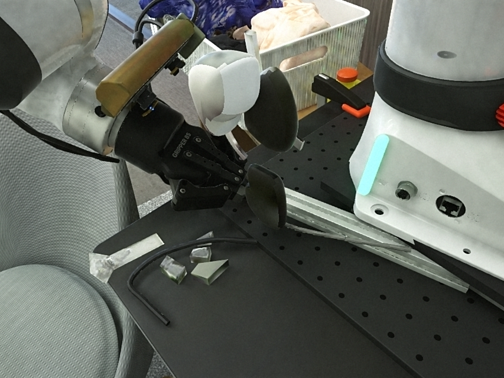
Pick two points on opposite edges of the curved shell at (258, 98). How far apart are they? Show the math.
True size ≈ 6.7 cm
Opposite edges: (206, 129), (288, 81)
Apparent size = √((288 - 206)² + (129 - 81)²) = 95 px
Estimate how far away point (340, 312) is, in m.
0.36
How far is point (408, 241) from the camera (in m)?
0.36
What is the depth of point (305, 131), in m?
0.57
